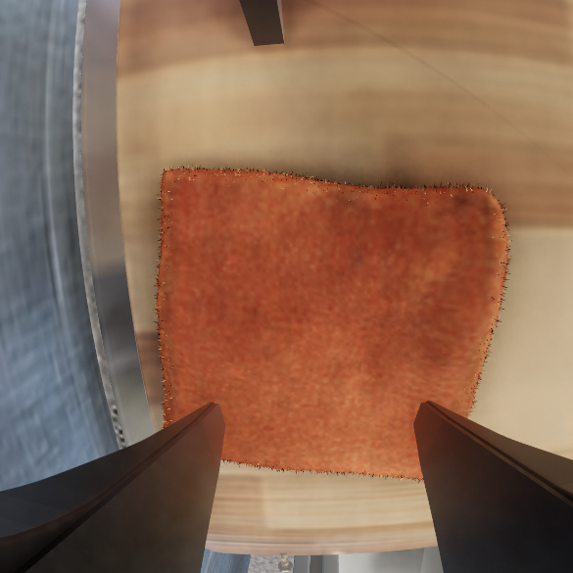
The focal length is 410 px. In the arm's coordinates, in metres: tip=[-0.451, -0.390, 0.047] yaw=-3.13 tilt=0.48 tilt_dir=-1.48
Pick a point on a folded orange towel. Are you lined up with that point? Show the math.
Folded orange towel: pixel (333, 310)
Spot straight below the gripper: (321, 377)
Offset right in the picture ≈ 0.004 m
Offset up in the picture ≈ 0.023 m
Picture right, in the arm's axes = (cos(yaw), sin(yaw)) = (cos(-3.13), sin(-3.13)) = (-1.000, -0.012)
Picture up, in the arm's axes = (-sin(yaw), cos(yaw)) = (0.012, -1.000)
Move = offset right * picture right + offset up * picture up = 0.004 * (-1.000, -0.012) + 0.023 * (0.012, -1.000) = (-0.004, -0.023) m
New position = tip + move = (-0.451, -0.390) + (-0.004, -0.023) = (-0.455, -0.413) m
Length of the move = sqrt((-0.004)^2 + (-0.023)^2) = 0.023 m
Lined up (within 0.02 m)? 0.023 >= 0.02, so no
